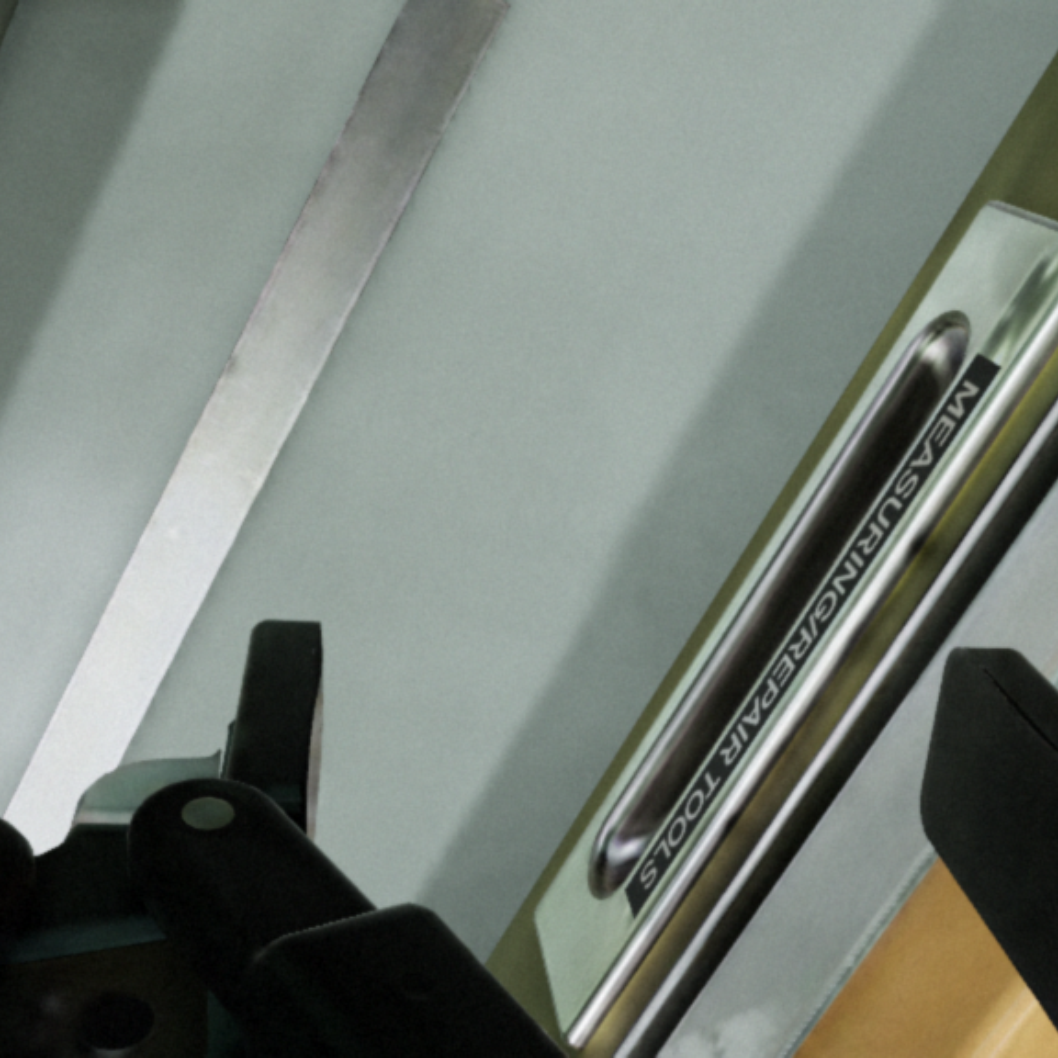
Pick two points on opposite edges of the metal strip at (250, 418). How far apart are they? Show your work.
True size ≈ 2.5 cm
Endpoints: (209, 397), (286, 437)
Size in pixels = √((286 − 209)² + (437 − 397)²) = 87 px
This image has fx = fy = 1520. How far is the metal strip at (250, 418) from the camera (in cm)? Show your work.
Distance = focal length × true size ÷ size in pixels = 1520 × 2.5 ÷ 87 = 43.7 cm
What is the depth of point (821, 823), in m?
0.300
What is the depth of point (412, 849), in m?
0.500
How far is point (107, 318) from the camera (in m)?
0.435
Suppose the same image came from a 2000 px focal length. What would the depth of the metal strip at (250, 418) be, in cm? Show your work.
Distance = focal length × true size ÷ size in pixels = 2000 × 2.5 ÷ 87 = 57.5 cm
